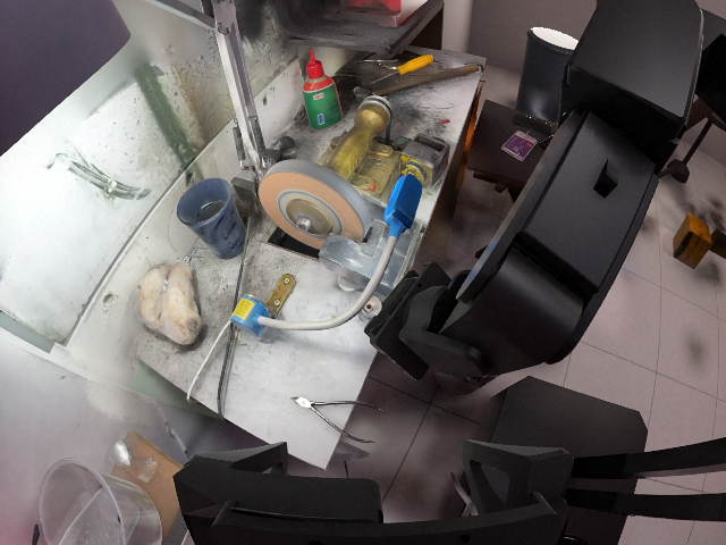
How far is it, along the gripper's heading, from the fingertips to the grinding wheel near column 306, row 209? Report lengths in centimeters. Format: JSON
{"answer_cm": 22.5}
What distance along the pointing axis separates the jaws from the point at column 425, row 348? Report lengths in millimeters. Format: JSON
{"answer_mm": 91}
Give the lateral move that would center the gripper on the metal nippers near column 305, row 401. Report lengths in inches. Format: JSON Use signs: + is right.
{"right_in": -2.8}
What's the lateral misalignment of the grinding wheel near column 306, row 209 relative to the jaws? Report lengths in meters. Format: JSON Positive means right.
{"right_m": -0.073}
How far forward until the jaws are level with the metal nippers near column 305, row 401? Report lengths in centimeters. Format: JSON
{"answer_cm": 19.7}
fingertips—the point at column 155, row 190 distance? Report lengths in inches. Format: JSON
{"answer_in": 16.3}
